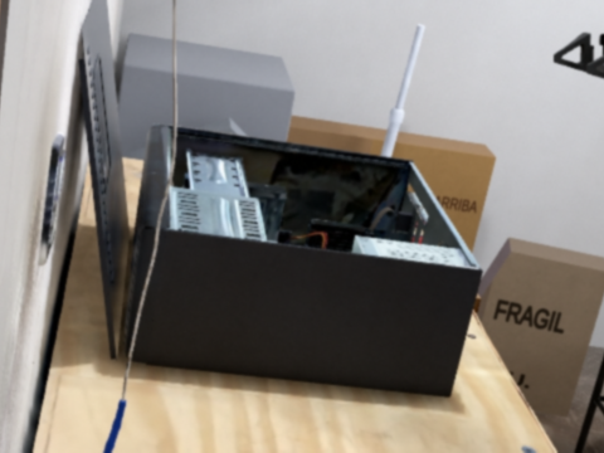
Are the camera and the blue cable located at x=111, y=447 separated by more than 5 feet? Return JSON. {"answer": false}
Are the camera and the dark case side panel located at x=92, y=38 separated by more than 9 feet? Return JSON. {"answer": false}
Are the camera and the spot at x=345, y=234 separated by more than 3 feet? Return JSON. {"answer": true}
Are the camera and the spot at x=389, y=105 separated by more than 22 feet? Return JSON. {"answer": false}
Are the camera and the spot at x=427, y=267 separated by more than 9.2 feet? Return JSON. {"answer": false}
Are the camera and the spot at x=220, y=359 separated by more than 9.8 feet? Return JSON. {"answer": false}
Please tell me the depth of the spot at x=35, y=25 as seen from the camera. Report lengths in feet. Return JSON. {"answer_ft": 2.3}
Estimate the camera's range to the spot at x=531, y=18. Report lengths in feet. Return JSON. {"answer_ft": 11.9}
